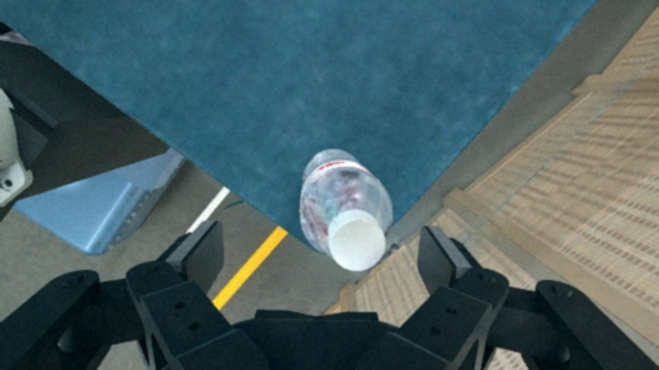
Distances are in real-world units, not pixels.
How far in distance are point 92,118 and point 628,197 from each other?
0.915 meters

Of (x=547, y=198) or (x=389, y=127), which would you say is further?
(x=547, y=198)

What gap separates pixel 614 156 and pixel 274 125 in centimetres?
79.6

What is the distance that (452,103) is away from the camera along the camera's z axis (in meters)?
0.374

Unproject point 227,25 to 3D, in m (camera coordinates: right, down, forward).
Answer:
(-0.107, -0.168, 0.353)

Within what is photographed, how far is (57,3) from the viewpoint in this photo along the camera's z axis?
34.8cm

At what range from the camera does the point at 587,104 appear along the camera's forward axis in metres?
0.982

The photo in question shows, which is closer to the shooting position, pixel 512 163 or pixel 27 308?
pixel 27 308

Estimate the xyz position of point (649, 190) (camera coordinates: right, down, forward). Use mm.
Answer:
(597, 11, 628)

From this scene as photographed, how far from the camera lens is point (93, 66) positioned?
1.190ft

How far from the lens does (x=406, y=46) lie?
1.178ft

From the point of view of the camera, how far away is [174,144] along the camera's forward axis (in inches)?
15.10

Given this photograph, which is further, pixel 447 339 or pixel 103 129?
pixel 103 129

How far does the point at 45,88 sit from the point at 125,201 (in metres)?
0.511

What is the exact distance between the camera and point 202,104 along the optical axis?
37.3 cm

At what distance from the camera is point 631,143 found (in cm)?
74.9

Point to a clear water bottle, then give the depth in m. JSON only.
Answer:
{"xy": [336, 186], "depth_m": 0.227}

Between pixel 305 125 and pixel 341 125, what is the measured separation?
4.1 centimetres
